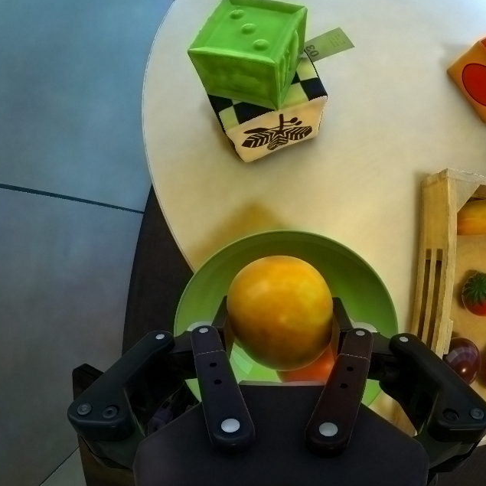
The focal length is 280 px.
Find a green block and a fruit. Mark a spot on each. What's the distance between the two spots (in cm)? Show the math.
Green block: at (268, 47), depth ≈ 11.4 cm
Fruit: at (265, 310), depth ≈ 12.0 cm
Offset in the image plane ≈ 13.6 cm
Depth offset = 12.0 - 11.4 = 0.6 cm
Total distance = sqrt(offset in the image plane^2 + depth offset^2) = sqrt(13.6^2 + 0.6^2) = 13.6 cm
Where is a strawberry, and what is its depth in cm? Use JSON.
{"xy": [480, 301], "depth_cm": 21.3}
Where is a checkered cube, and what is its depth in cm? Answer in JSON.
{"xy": [259, 131], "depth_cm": 18.3}
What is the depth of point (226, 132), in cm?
17.2
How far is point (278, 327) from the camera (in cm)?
11.9
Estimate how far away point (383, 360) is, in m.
0.109
